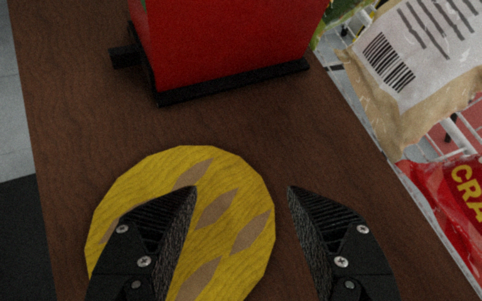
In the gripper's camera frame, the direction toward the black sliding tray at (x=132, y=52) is up.
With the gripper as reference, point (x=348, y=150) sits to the right.
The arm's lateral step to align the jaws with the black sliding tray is four inches left.
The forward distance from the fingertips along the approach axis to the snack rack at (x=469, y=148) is five inches.
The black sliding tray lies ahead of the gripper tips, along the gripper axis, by four inches.
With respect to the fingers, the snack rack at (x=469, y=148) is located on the right.
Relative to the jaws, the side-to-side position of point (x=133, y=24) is four inches left.
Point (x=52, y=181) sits six inches from the gripper's fingertips.
